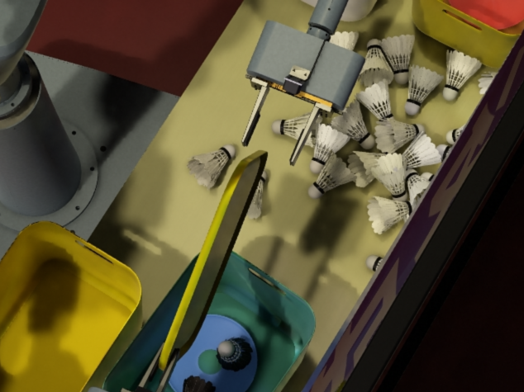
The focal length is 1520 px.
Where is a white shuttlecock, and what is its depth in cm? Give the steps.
Pixel: (413, 130)
Opposite edges: (396, 150), (401, 122)
Size in pixels = √((401 − 396)² + (150 − 122)²) = 28 px
True size ≈ 4.9 cm
Distance = focal length × true size ÷ size in pixels = 1520 × 4.9 ÷ 28 = 266.0 cm
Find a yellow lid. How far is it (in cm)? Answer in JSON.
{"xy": [182, 335], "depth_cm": 221.1}
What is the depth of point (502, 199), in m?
3.356
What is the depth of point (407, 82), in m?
2.710
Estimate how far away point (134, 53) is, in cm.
352.4
